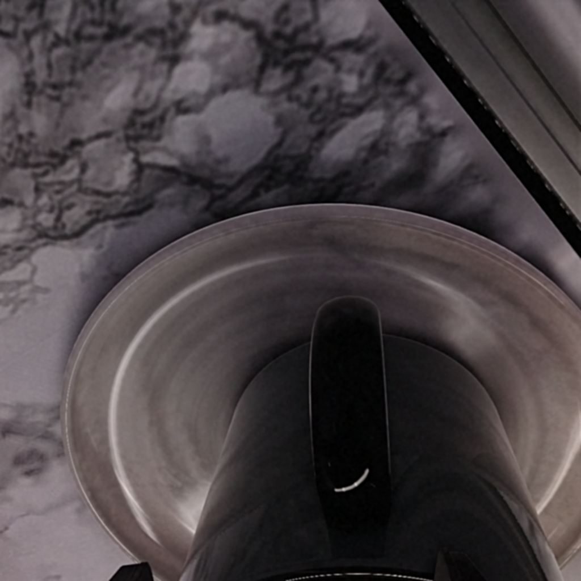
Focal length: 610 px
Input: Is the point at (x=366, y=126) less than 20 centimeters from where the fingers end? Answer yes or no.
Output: yes
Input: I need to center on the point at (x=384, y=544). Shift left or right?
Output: right
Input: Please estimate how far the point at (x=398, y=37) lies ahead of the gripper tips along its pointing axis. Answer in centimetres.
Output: 10.6 centimeters
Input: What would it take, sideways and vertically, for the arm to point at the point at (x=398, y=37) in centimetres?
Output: 2.7 centimeters to the right, then 7.3 centimeters up
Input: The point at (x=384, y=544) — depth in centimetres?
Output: 11.2 centimeters
